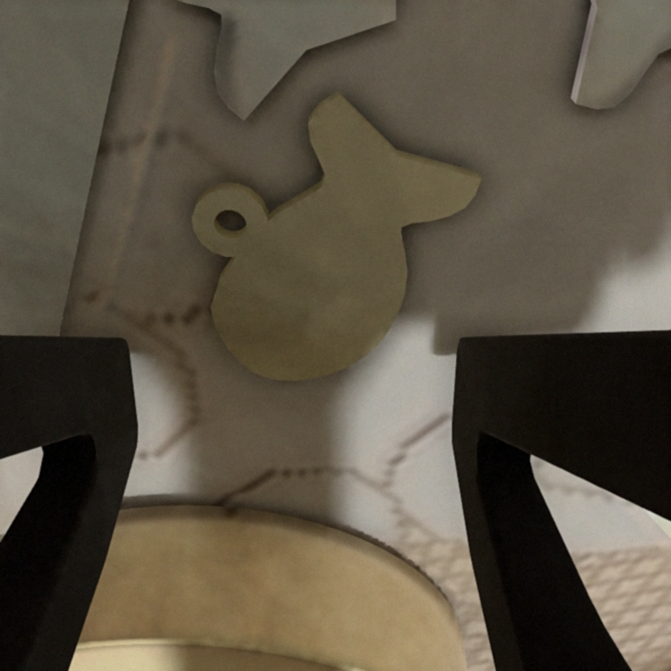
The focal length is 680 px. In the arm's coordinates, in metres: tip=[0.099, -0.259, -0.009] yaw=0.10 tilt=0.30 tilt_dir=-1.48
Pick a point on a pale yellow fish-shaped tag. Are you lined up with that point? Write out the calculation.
Pale yellow fish-shaped tag: at (309, 305)
Spot straight below the gripper: (297, 340)
Offset right in the image ≈ 0.002 m
Offset up in the image ≈ 0.006 m
Image right, in the arm's axes = (cos(yaw), sin(yaw)) = (cos(0.10), sin(0.10)) = (0.995, 0.100)
Image up, in the arm's axes = (-sin(yaw), cos(yaw)) = (-0.100, 0.995)
Move = offset right × image right + offset up × image up = 0.002 × (0.995, 0.100) + 0.006 × (-0.100, 0.995) = (0.001, 0.006) m
Target = tip + move = (0.099, -0.259) + (0.001, 0.006) = (0.100, -0.253) m
Length of the move = √(0.001² + 0.006²) = 0.006 m
Lined up (within 0.02 m)? 0.006 < 0.02, so yes
